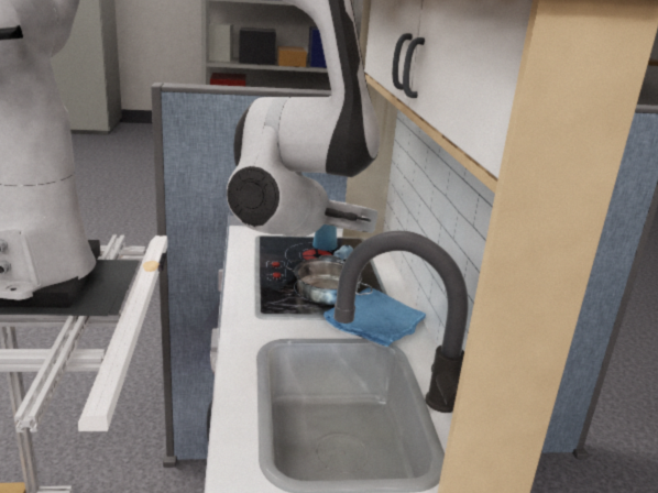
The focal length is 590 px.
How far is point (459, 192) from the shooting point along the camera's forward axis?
2.280ft

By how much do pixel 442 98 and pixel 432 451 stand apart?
0.344m

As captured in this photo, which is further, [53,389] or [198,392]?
[198,392]

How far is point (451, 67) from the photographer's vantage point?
1.778 feet

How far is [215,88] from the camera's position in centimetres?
105.5

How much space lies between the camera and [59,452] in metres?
1.390

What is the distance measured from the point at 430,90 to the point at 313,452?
41.4 centimetres

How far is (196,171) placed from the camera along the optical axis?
1.113 metres

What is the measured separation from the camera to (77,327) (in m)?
0.736

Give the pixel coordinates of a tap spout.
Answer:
(349,289)

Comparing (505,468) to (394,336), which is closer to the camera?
(505,468)

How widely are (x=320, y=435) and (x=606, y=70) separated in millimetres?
493

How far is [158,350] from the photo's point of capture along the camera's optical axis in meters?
1.795

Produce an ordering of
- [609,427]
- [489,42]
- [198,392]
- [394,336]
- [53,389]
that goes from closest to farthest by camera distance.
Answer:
[489,42]
[53,389]
[394,336]
[198,392]
[609,427]

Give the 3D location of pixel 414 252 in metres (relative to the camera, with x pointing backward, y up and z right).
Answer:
(-0.603, -0.006, 0.086)

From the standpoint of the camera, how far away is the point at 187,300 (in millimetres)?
1225

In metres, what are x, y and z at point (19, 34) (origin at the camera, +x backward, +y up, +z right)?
(-0.548, 0.202, -0.296)

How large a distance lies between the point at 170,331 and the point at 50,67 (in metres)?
0.694
